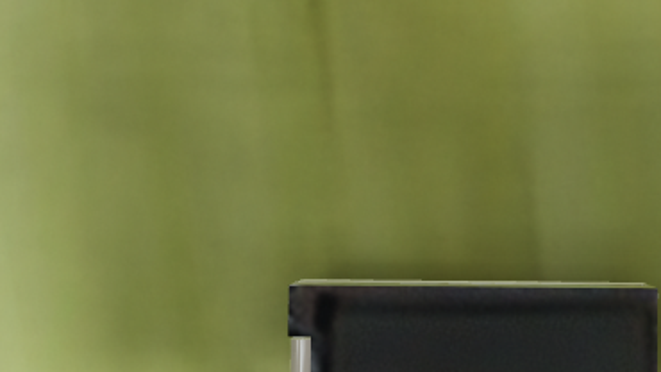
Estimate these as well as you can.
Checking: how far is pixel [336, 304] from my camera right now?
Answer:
145 millimetres
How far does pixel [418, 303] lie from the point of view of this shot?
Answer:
142 millimetres
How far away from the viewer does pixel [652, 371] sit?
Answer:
136 millimetres
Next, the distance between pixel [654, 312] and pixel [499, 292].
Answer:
27 millimetres
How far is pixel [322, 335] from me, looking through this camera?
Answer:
145 millimetres
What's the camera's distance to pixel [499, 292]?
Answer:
140 millimetres
